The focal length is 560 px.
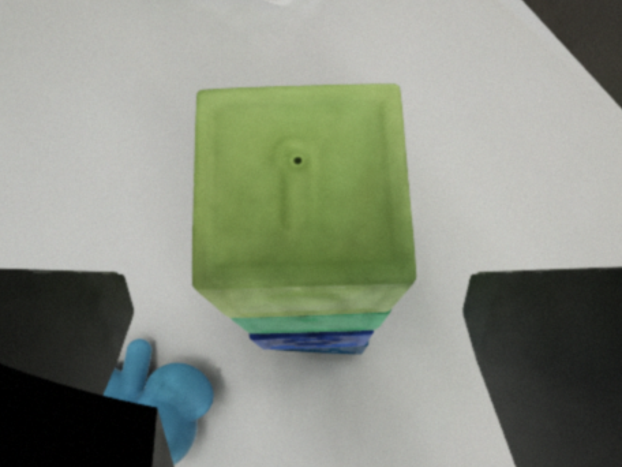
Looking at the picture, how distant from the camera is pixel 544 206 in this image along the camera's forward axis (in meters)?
0.359

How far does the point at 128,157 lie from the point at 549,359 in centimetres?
33.9

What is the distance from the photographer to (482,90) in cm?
38.2

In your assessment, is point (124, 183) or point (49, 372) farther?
point (124, 183)

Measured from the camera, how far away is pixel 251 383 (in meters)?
0.334

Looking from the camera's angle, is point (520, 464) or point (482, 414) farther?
point (482, 414)

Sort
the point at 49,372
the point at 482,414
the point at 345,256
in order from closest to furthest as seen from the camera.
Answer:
the point at 49,372 → the point at 345,256 → the point at 482,414

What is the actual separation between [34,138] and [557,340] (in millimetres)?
383

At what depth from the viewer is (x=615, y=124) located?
1.224 ft

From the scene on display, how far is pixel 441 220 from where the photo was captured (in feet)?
1.175

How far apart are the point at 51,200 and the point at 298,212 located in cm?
28.5

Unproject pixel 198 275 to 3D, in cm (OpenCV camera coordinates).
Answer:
(-2.7, 1.0, 13.5)

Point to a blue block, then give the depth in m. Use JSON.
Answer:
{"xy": [311, 343], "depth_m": 0.269}

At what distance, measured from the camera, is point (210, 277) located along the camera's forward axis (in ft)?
0.440

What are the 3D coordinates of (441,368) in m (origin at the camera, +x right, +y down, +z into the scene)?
(0.078, 0.080, 0.333)

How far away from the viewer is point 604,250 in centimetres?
35.0

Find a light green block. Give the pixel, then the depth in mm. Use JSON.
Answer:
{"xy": [321, 225], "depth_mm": 138}

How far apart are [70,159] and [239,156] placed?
0.901 ft

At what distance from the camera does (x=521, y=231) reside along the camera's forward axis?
35.5 cm
